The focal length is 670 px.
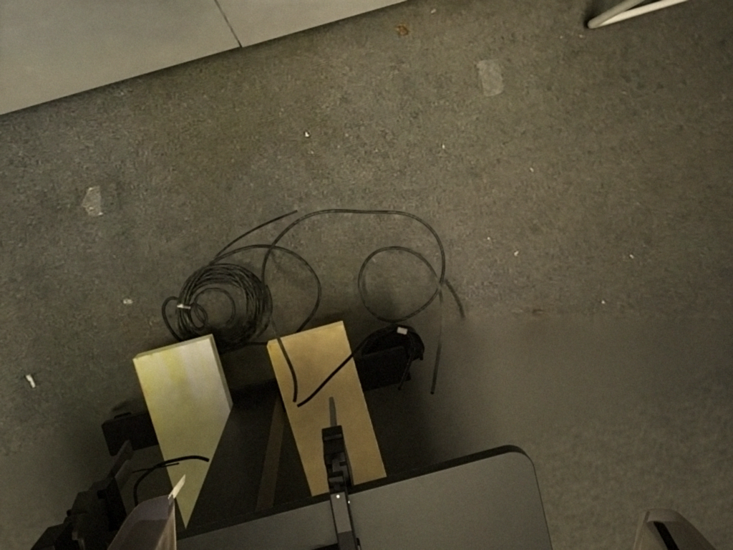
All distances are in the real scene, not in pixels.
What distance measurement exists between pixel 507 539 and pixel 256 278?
31.09 inches

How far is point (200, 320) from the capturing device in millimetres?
1275

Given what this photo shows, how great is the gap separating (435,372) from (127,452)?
46.9 centimetres

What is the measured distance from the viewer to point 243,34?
1.02 m

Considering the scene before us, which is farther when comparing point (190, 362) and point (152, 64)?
point (190, 362)

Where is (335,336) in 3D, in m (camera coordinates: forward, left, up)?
(1.171, 0.055, -0.109)

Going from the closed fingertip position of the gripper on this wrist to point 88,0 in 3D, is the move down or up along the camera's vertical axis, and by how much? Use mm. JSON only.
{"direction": "up", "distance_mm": 339}

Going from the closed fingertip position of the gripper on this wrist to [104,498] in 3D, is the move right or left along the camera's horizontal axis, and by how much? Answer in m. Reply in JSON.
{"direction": "left", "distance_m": 0.270}

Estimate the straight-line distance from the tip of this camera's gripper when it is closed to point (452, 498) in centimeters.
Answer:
46.9

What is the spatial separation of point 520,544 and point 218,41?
828mm

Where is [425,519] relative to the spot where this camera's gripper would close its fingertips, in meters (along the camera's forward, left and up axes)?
(0.442, -0.045, -0.164)

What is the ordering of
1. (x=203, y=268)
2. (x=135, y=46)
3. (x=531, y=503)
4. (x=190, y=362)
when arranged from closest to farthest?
1. (x=531, y=503)
2. (x=135, y=46)
3. (x=190, y=362)
4. (x=203, y=268)

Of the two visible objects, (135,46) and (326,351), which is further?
(326,351)

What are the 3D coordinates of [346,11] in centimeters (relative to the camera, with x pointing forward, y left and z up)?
(107.0, 3.2, 42.3)

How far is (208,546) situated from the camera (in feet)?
1.87

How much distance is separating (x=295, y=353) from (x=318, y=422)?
132mm

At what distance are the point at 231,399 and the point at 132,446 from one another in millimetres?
198

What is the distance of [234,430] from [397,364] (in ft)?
1.07

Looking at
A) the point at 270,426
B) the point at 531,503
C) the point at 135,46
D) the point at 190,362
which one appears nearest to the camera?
the point at 531,503

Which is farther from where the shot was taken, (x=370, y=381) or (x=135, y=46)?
(x=370, y=381)

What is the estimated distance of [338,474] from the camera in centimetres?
54.8

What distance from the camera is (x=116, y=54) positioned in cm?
93.6

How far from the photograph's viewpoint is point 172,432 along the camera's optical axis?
117.3 cm

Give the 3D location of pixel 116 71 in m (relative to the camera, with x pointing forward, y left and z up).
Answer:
(1.031, 0.386, 0.315)

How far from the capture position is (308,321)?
1292 mm

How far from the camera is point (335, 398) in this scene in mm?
1186

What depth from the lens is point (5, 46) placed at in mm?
770
